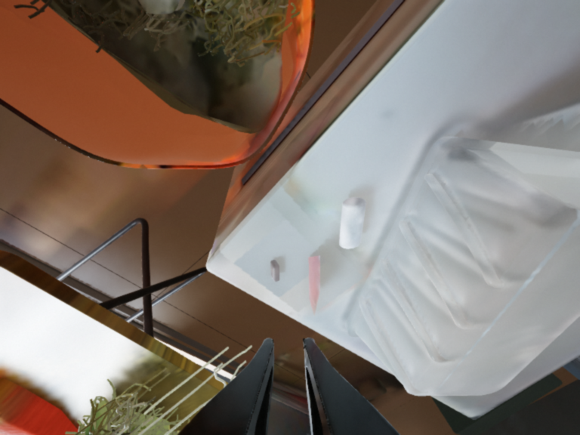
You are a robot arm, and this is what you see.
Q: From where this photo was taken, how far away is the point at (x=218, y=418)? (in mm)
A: It's roughly 62 millimeters from the lens.
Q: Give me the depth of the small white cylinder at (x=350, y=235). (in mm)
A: Estimated at 183 millimeters.
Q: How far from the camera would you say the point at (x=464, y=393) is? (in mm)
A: It's roughly 178 millimeters from the lens.
